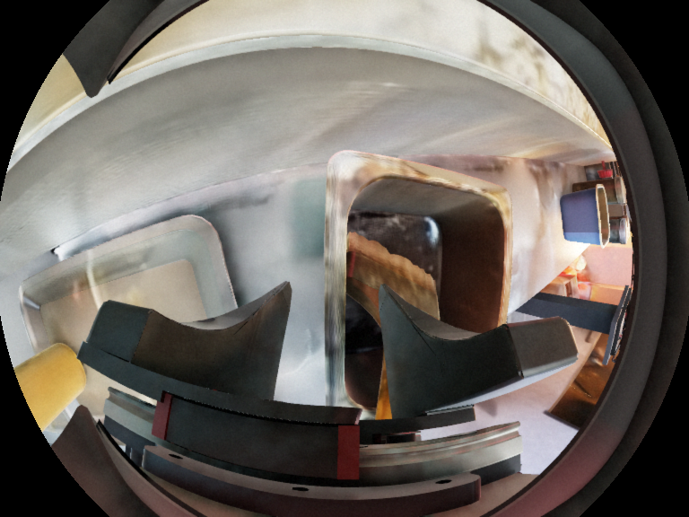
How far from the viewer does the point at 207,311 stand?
0.619 feet

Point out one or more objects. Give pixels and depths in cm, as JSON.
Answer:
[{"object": "blue-purple tub", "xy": [588, 207], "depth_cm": 29.5}]

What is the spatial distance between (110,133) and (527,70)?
6.77 inches

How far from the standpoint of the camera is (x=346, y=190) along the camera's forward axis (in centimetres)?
12.2

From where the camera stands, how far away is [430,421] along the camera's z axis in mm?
64

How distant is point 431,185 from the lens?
0.463 feet

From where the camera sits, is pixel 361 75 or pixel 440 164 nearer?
pixel 361 75

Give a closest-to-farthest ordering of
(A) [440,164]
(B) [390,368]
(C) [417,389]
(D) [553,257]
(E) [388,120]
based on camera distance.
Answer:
(C) [417,389]
(B) [390,368]
(E) [388,120]
(A) [440,164]
(D) [553,257]

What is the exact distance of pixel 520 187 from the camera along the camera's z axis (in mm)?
315

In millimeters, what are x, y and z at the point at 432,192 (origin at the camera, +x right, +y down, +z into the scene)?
(61, -46, 155)

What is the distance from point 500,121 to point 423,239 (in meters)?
0.133

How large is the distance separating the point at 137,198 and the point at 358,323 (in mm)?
216

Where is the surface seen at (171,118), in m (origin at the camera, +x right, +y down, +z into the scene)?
(-0.070, -0.057, 0.069)

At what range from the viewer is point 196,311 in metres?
0.187

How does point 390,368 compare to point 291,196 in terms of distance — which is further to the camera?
point 291,196

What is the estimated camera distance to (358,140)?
6.38 inches

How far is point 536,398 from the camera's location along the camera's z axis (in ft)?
2.570

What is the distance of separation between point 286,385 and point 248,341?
168 mm
